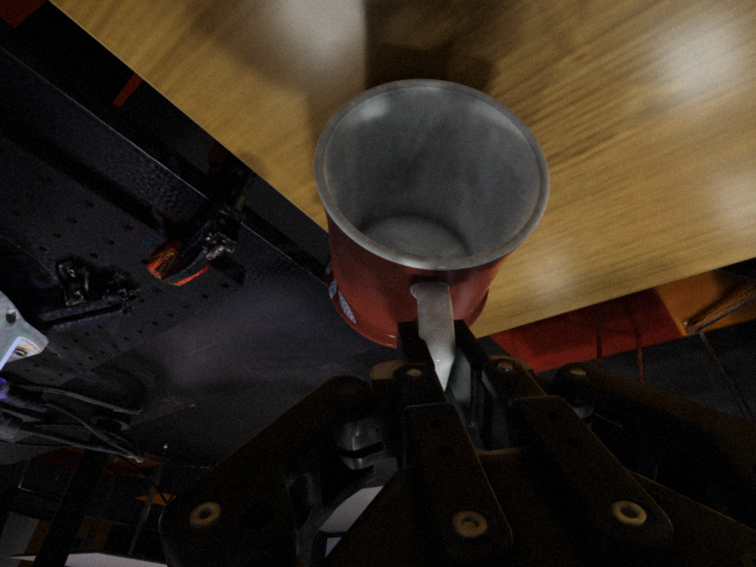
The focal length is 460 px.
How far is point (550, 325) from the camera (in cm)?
177.6
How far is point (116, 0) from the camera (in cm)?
20.6
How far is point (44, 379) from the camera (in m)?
0.528
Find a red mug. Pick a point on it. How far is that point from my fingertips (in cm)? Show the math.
Where the fingertips would meet: pixel (429, 343), depth: about 17.4 cm
Red mug: pixel (413, 220), depth: about 27.2 cm
Forward = object depth - fingertip depth = 27.2 - 17.4 = 9.8 cm
Right of the fingertips: about 0.1 cm
Down from the fingertips: about -5.9 cm
Straight-line distance = sqrt(forward^2 + right^2 + down^2) = sqrt(9.8^2 + 0.1^2 + (-5.9)^2) = 11.4 cm
